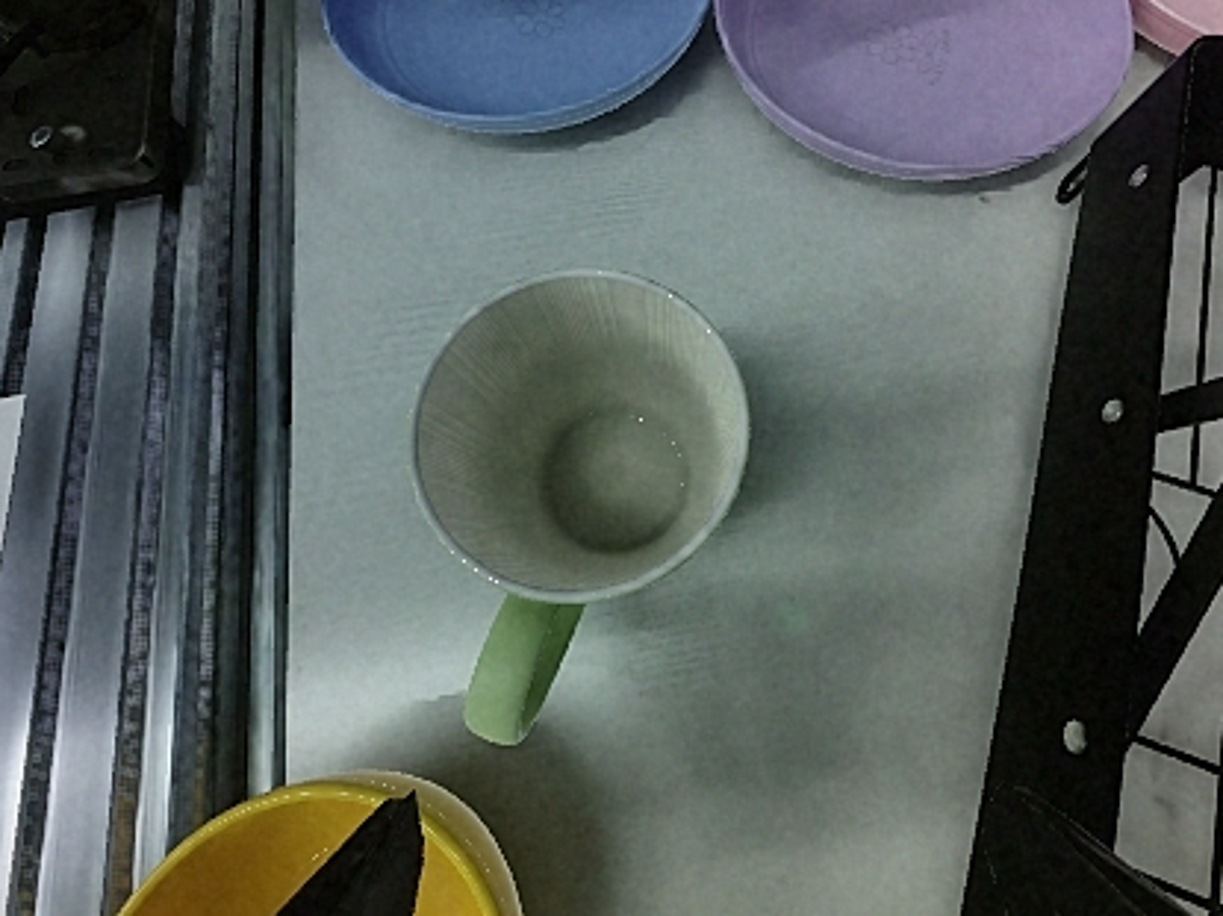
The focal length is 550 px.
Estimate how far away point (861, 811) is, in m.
0.191
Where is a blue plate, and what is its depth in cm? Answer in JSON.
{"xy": [411, 1], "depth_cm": 30.2}
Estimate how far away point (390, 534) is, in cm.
22.1
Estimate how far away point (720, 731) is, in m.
0.199
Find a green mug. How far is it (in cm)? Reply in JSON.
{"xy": [579, 399], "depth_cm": 21.8}
